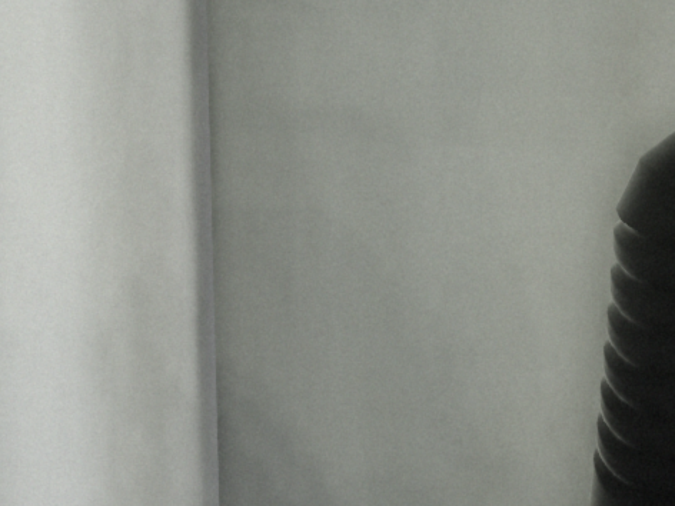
<question>What's the depth of the surface at (43,420) in this frame?</question>
<answer>The surface at (43,420) sits about 0.115m away.</answer>
<question>Could you figure out which of the surface at (148,169) and the surface at (651,303) is farther away?</question>
<answer>The farther one is the surface at (148,169).</answer>
<question>distance from camera to the surface at (175,420)?</question>
<answer>The depth is 0.164m.</answer>
<question>Please estimate how far the surface at (148,169) lies from the surface at (544,15).</question>
<answer>Estimated: 0.065m.</answer>
<question>Camera-to-surface at (544,15) range?</question>
<answer>About 0.169m from the camera.</answer>
<question>Roughly how far is the surface at (175,420) from the surface at (192,66) in the actual scene?</question>
<answer>Approximately 0.056m.</answer>
<question>Find the depth of the surface at (436,123).</question>
<answer>About 0.172m from the camera.</answer>
